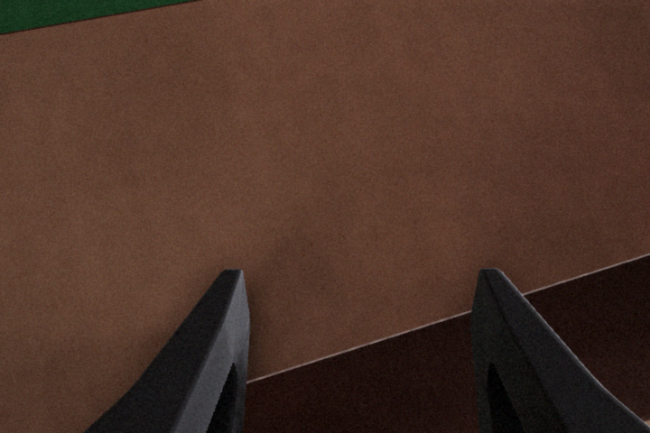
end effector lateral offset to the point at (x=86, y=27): 6 cm left
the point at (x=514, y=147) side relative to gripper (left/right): Right
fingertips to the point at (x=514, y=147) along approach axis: 4 cm
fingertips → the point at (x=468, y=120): 5 cm
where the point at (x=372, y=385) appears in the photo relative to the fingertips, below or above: Below
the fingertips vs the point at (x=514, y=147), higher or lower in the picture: Lower
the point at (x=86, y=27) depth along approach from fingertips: 5 cm
